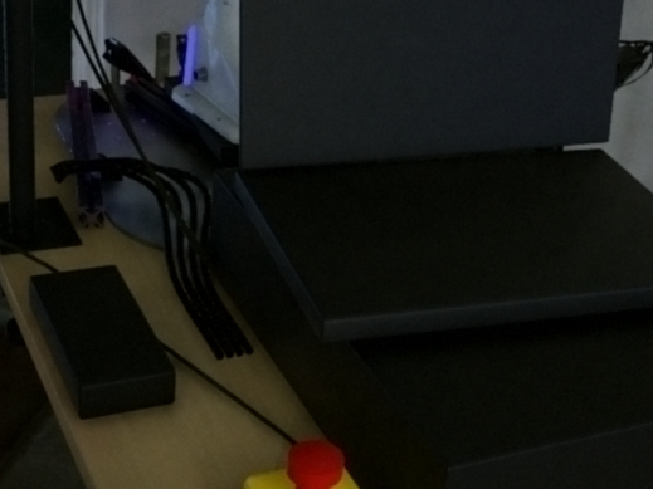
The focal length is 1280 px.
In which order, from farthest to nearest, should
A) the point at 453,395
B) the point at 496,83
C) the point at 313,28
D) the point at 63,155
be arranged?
the point at 63,155
the point at 496,83
the point at 313,28
the point at 453,395

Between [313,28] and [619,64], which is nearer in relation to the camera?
[313,28]

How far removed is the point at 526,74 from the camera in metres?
1.18

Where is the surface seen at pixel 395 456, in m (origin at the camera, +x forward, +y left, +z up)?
(0.906, -0.049, -0.150)

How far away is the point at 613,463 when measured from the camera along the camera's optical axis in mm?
903

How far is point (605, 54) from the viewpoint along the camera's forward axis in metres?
1.20

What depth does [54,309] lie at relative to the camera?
3.588 feet

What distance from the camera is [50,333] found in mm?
1076

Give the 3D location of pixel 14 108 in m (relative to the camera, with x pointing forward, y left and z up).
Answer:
(1.188, 0.287, 0.125)

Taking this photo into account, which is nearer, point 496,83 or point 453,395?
point 453,395

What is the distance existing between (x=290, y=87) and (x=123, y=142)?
40.4cm

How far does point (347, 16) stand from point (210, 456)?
1.291 ft

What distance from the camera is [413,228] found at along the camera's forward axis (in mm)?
1062

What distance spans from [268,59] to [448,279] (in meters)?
0.26

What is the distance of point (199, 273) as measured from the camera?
4.056ft

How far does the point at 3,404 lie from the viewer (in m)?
2.55

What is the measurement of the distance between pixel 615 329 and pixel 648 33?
1.27 m
